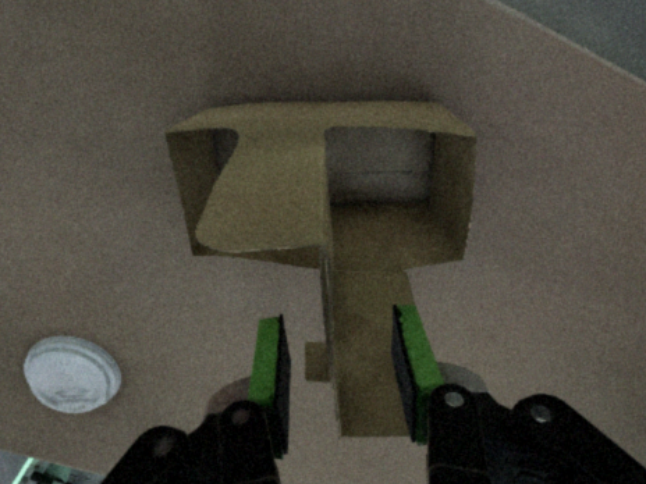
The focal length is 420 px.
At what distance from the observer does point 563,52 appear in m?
0.305

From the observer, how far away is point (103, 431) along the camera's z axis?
462 mm

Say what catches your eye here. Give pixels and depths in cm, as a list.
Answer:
- brown cardboard box [290, 163]: 18.8 cm

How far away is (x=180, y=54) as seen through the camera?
0.298 m

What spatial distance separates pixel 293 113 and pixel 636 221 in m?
0.310

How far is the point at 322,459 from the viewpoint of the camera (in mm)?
492

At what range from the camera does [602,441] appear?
0.090 meters

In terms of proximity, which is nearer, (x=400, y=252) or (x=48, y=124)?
(x=400, y=252)

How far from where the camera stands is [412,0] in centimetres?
28.8

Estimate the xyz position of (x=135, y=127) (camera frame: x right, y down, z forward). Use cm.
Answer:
(-14.1, -8.7, 31.9)

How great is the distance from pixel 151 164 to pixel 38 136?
0.277 feet

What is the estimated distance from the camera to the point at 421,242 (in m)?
0.299

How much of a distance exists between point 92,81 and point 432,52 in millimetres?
244

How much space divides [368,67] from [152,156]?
0.177 m

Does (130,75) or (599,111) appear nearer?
(130,75)

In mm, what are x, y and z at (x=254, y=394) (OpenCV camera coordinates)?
(-19, 41, 114)

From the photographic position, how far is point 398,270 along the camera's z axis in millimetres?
269

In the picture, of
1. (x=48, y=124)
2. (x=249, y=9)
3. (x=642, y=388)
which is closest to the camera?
(x=249, y=9)
